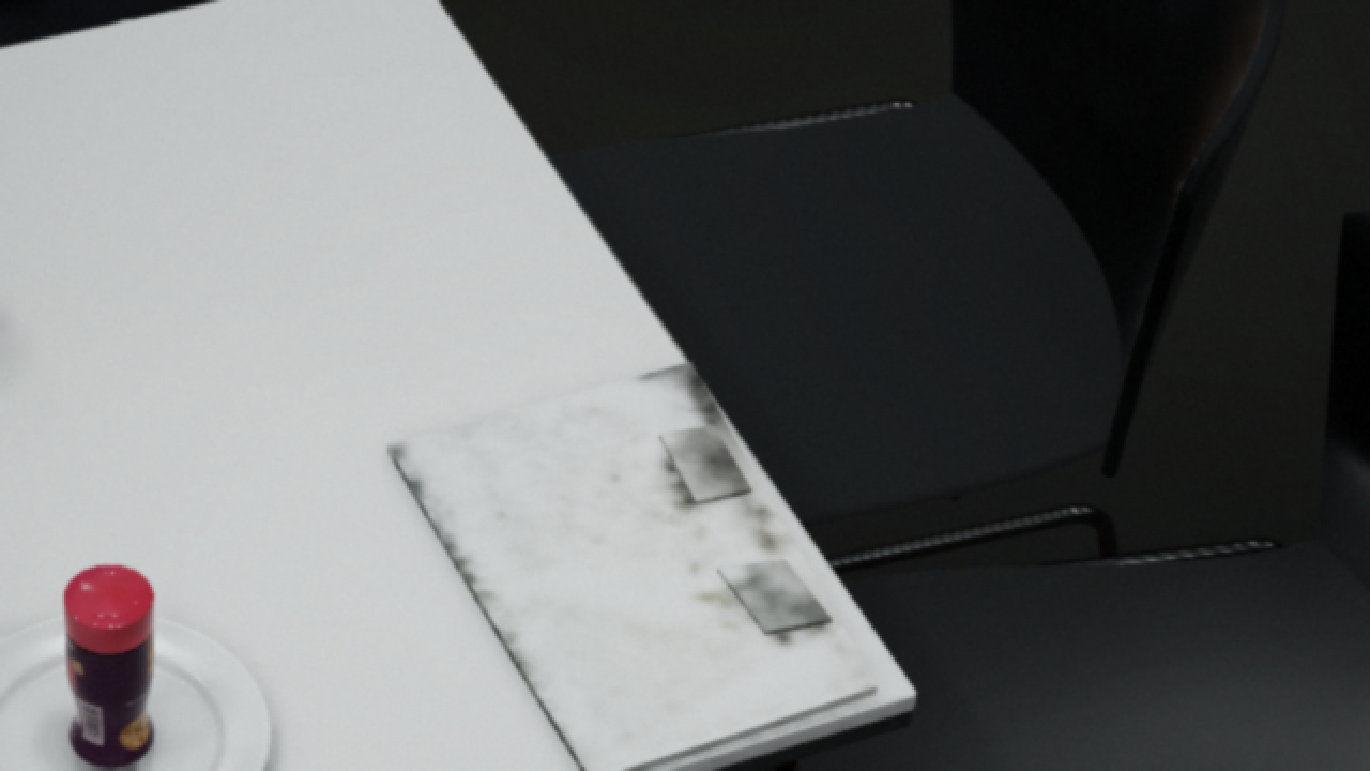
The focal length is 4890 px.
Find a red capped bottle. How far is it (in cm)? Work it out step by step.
Location: (112, 694)
Edge pixels: (72, 698), (147, 698)
Apparent size = 147 - 72 = 75 px
Physical size ~ 4.2 cm
Distance from the camera = focal length * physical size / apparent size = 4890 * 4.2 / 75 = 273.8 cm
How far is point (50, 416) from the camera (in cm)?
299.1
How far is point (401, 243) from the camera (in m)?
3.13
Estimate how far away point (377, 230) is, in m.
3.13
